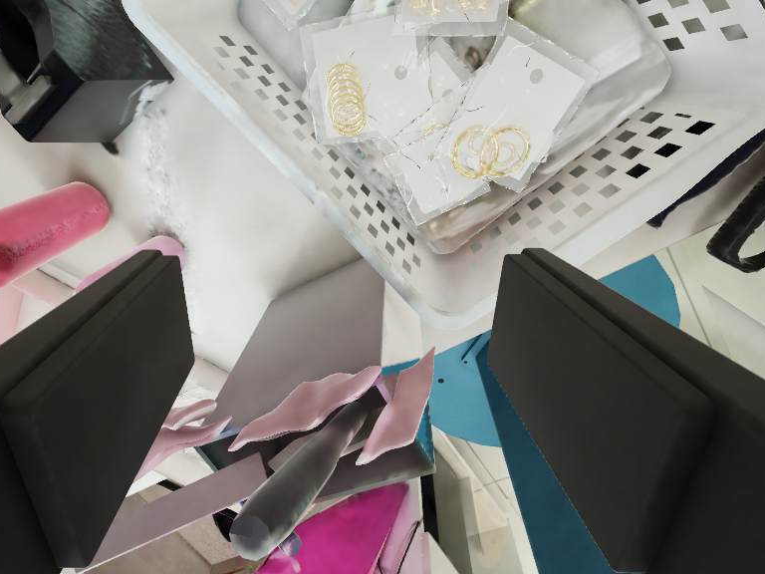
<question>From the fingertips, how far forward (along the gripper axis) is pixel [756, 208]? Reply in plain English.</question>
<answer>The axial distance from the jaws to pixel [756, 208] is 160 mm.</answer>
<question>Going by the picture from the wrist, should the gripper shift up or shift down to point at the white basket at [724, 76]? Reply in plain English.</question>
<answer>To aim directly at the white basket at [724, 76], the end effector must shift, in its own camera frame, up.</answer>
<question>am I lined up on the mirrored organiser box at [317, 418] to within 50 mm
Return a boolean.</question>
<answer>false</answer>
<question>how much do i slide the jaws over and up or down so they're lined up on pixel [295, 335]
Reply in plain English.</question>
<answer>To face pixel [295, 335] head-on, the hand should translate 22 mm left and 91 mm down.</answer>
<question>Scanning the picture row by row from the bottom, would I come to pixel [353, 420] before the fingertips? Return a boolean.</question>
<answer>True.</answer>
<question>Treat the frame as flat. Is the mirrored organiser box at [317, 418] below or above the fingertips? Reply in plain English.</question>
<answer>The mirrored organiser box at [317, 418] appears below the fingertips in the frame.</answer>
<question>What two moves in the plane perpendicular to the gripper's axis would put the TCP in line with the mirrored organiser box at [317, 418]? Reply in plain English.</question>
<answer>To line the gripper up with the mirrored organiser box at [317, 418] in its own frame, it should move 6 mm left and 77 mm down.</answer>
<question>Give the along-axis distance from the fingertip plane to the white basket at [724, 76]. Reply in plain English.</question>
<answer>In the gripper's forward direction, the gap from the tips to the white basket at [724, 76] measures 147 mm.</answer>
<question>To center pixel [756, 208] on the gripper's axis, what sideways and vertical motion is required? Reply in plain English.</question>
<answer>In the end effector's frame, pointing the fingers straight at pixel [756, 208] calls for a shift of 228 mm right and 17 mm down.</answer>
